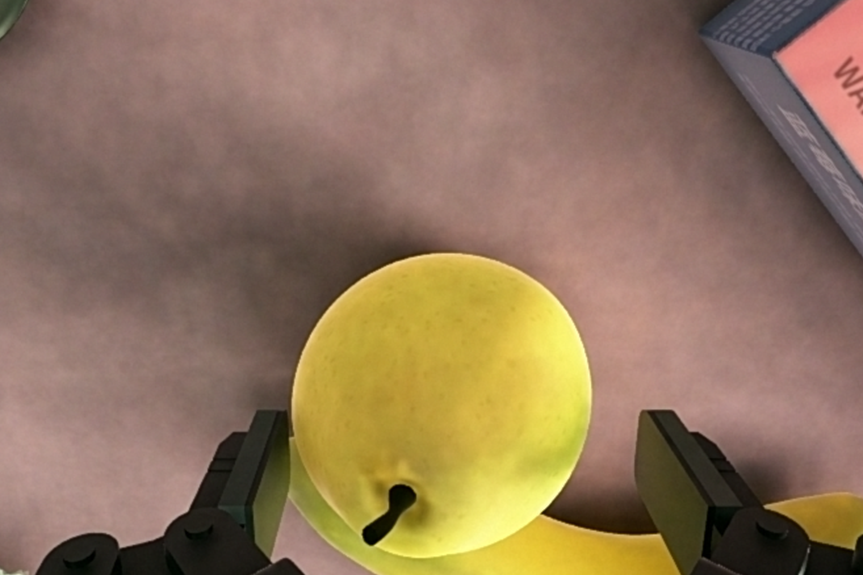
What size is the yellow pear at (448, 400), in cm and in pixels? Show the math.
Actual size ≈ 7.0 cm
Opposite edges: (298, 451), (585, 355)
Size in the image = √((585 − 298)² + (451 − 355)²) = 303 px
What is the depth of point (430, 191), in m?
0.194
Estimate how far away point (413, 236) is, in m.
0.198
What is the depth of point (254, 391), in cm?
21.4
